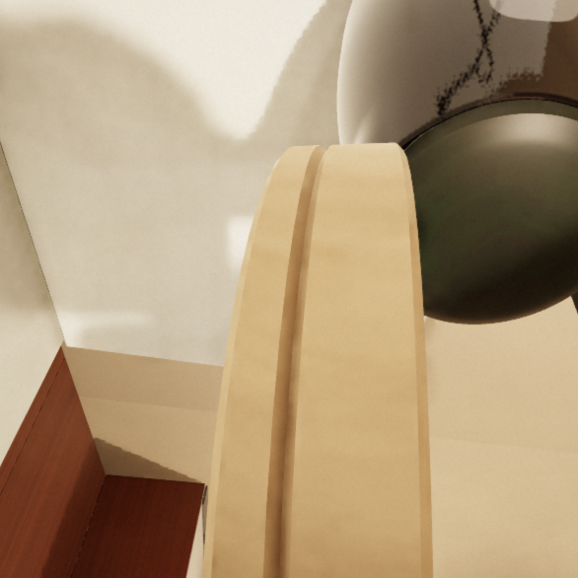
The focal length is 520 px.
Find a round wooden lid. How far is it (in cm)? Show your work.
Location: (331, 507)
Opposite edges: (214, 439), (428, 439)
Size in the image = 428 − 214 = 214 px
Physical size ≈ 1.8 cm
Depth = focal length × physical size ÷ size in the image = 520 × 1.8 ÷ 214 = 4.4 cm
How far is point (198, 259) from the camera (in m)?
0.507
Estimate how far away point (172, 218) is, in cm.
47.0
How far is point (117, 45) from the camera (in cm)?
36.1
